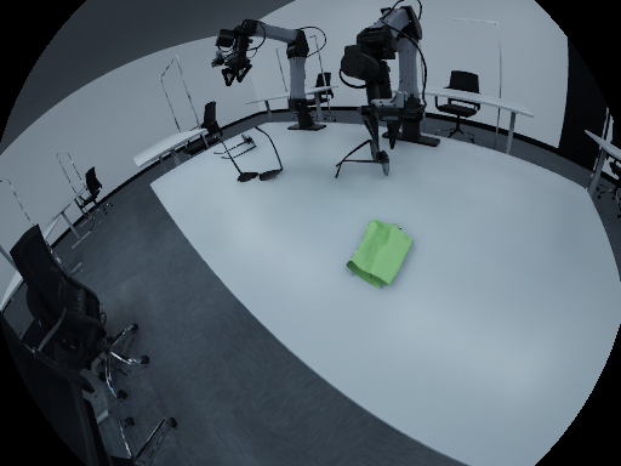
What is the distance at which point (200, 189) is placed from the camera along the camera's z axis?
648mm

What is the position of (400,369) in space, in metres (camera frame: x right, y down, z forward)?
(0.095, 0.143, 0.190)

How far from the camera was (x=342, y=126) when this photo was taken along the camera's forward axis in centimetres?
87.7

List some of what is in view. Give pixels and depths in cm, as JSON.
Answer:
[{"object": "black sunglasses", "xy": [380, 155], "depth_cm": 49.4}, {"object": "green cloth", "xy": [389, 240], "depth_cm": 31.2}]

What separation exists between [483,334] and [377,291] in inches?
5.90

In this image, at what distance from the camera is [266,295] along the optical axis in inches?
11.81

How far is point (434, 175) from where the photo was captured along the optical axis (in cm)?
45.8

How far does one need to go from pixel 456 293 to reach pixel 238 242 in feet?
1.213

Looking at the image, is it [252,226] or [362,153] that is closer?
[252,226]

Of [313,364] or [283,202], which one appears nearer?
[313,364]

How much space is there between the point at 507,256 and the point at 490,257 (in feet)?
0.117

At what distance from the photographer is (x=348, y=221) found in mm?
389

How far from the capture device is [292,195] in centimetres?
49.2

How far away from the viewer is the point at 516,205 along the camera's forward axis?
1.069 ft

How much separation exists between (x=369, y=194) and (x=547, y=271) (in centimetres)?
37.5

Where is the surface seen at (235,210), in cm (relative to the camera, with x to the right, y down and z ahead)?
(-17.3, -5.2, 49.5)

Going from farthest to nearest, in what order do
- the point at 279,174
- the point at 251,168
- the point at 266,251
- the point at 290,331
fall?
1. the point at 251,168
2. the point at 279,174
3. the point at 266,251
4. the point at 290,331

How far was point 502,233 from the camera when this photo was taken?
286 mm
